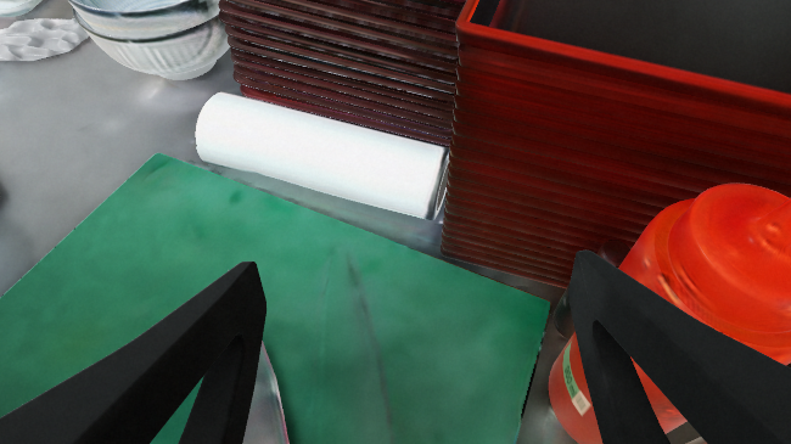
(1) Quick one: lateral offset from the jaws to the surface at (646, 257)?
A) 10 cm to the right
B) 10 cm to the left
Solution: A
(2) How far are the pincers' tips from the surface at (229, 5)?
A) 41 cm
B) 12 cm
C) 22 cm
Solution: A
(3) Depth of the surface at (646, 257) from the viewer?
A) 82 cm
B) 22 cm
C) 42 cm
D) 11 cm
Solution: B
